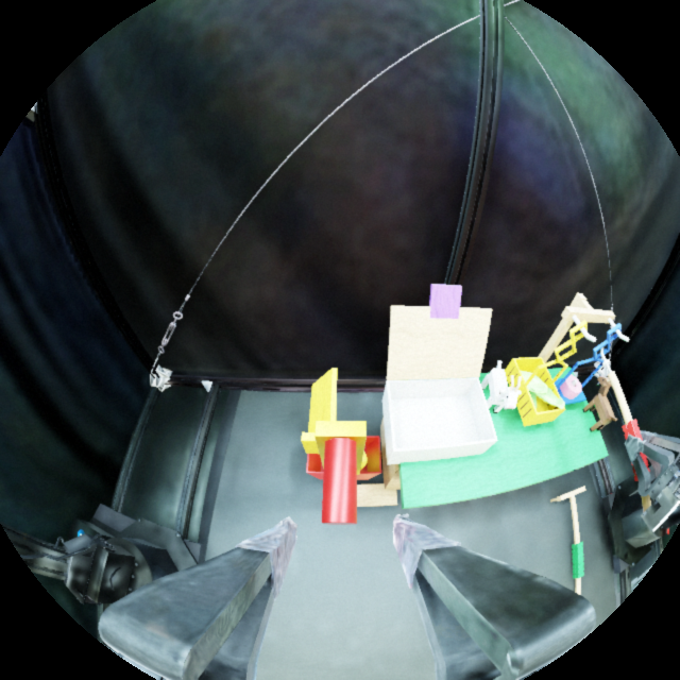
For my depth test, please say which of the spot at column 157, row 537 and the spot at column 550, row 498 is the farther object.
The spot at column 550, row 498

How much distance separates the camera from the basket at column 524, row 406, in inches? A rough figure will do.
11 inches

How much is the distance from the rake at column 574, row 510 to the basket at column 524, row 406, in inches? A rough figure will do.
12 inches

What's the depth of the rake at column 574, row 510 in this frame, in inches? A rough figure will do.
11 inches

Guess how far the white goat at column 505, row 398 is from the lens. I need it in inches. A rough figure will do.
11 inches

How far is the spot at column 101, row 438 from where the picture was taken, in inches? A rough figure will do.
13 inches

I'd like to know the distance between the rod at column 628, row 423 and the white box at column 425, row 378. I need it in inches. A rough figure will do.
11 inches

